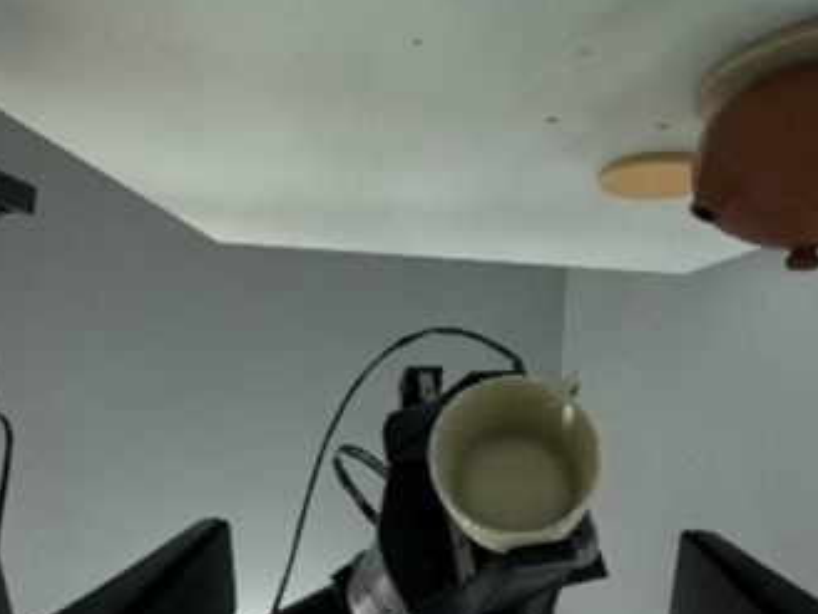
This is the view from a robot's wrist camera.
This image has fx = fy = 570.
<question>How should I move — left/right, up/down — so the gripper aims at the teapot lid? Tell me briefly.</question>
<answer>Just 5.3 inches right and 1.8 inches up.</answer>
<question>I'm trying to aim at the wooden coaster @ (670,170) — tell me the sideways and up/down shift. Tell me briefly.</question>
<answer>Approximately 5.2 inches right and 2.7 inches up.</answer>
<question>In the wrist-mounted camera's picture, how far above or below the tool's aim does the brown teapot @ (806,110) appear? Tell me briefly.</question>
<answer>Estimate: 3.5 inches up.</answer>
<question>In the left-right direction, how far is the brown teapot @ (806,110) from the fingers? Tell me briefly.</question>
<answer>Best guess: 5.0 inches right.</answer>
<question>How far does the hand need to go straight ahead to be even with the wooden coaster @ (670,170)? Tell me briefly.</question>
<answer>Still 11.1 inches.</answer>
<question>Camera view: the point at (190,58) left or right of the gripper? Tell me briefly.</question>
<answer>Going by the photo, left.</answer>
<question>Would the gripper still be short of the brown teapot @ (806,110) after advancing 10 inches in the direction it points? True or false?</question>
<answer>false</answer>
